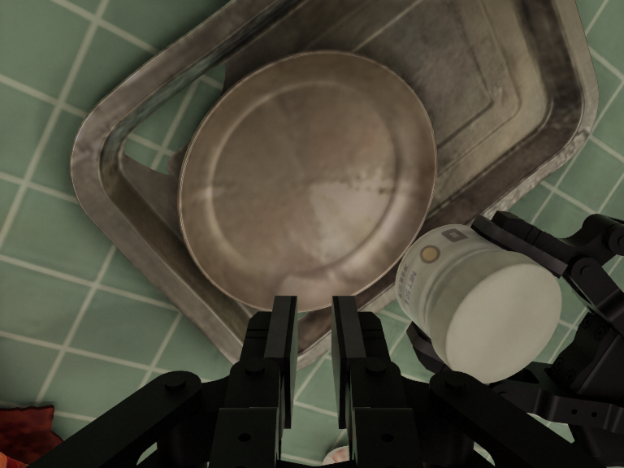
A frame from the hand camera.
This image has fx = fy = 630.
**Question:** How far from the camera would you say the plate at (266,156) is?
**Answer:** 31.0 centimeters

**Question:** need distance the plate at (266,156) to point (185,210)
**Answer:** 4.7 centimeters

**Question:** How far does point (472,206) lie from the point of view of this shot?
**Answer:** 36.3 centimeters

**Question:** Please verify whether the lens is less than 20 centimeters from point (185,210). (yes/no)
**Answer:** no

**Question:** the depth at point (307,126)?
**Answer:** 31.2 centimeters

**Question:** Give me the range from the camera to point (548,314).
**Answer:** 24.8 centimeters

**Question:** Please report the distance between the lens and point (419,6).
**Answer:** 31.0 centimeters

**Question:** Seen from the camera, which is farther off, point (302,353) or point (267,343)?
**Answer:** point (302,353)

